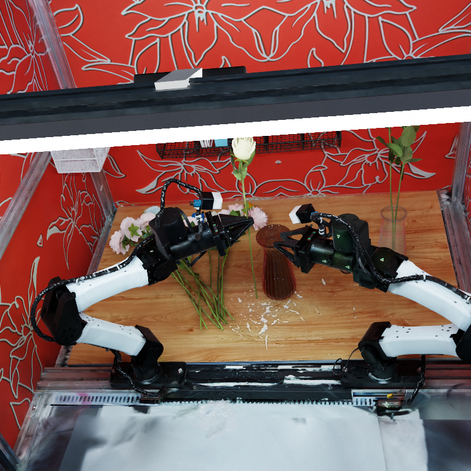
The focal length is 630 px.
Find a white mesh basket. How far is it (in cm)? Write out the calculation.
Position in the image: (99, 152)
Edges: (54, 162), (105, 159)
Size in pixels = sqrt((105 - 54)^2 + (162 - 159)^2) = 51 px
Real size ≈ 14.7 cm
Distance = focal length * real size / size in pixels = 630 * 14.7 / 51 = 181.6 cm
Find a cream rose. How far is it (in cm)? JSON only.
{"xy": [241, 152], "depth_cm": 131.3}
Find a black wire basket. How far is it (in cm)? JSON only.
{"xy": [339, 134], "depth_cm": 182.7}
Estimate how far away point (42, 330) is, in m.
1.756
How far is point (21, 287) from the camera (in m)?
1.650
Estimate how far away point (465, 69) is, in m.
0.735
